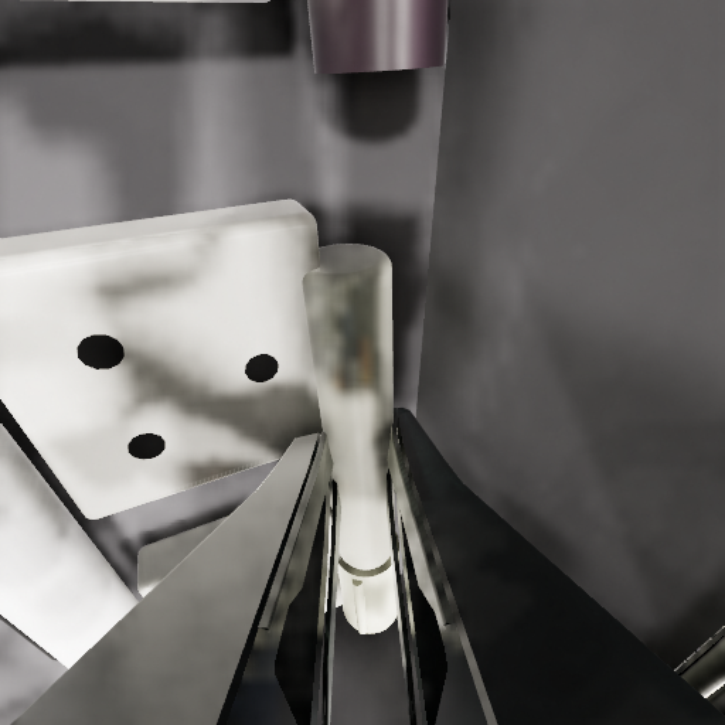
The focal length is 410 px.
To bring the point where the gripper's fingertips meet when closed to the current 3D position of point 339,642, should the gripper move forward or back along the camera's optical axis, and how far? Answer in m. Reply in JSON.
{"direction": "forward", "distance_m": 0.045}

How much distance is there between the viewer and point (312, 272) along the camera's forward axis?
0.066m

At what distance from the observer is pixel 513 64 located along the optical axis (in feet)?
0.186

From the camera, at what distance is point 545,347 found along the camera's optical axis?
0.064 meters

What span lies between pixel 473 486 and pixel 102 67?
9.8 cm

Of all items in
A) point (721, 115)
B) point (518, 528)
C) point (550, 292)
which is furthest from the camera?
point (518, 528)

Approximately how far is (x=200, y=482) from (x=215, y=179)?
5.6cm

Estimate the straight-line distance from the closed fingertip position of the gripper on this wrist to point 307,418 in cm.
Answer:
2.1

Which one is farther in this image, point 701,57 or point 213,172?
point 213,172

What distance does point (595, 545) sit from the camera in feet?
0.210

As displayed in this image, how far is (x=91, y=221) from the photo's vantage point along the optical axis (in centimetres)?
6.2

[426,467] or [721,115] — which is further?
[426,467]

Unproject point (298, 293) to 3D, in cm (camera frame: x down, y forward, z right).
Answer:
(-1.1, 6.8, -1.1)

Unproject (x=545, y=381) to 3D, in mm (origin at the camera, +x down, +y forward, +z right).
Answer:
(3, 66, 29)

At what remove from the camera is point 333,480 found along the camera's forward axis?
9.5cm

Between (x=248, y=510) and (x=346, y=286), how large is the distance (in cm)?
3.7

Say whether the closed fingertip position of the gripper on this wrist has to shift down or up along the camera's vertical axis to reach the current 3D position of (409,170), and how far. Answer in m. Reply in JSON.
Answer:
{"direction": "up", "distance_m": 0.053}

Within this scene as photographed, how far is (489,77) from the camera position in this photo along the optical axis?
6.1 cm

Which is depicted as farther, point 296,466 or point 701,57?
point 296,466

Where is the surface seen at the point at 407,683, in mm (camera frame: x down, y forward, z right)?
(59, 76, 8)

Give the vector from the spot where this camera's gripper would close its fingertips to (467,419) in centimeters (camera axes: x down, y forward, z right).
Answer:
(-0.4, -1.1, 2.4)

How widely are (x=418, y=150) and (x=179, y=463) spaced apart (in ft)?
0.239

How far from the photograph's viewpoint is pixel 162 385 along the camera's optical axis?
0.221 ft

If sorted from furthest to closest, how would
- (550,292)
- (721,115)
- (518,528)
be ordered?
(518,528) > (550,292) > (721,115)

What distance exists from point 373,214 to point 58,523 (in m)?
0.080

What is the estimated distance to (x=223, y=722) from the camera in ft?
0.111

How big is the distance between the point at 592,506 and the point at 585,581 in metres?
0.015
